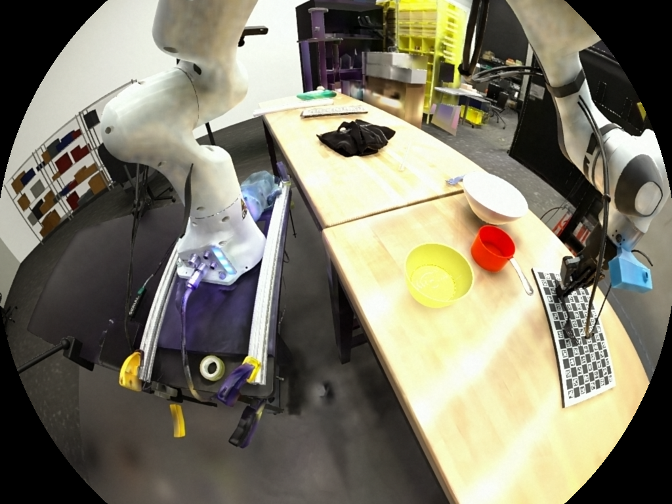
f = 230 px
Guess how far the yellow bowl at x=447, y=282 is from the lens.
=> 37.7 centimetres
The point at x=239, y=346 is how far from the camera?
=> 36.2 centimetres
checking depth order, the white bowl at x=490, y=200 or the red measuring cup at x=500, y=244 nearer the camera?
=> the red measuring cup
Would you say the black cloth at x=347, y=145 is behind the tape roll at x=205, y=365, depth-wise, from the camera's view? Answer yes or no.
=> yes
I want to know how far the point at x=266, y=191 is from the camera.
=> 59.3 centimetres
Between the black cloth at x=347, y=145 and the red measuring cup at x=500, y=244, what's the distance?
=> 52.0 centimetres
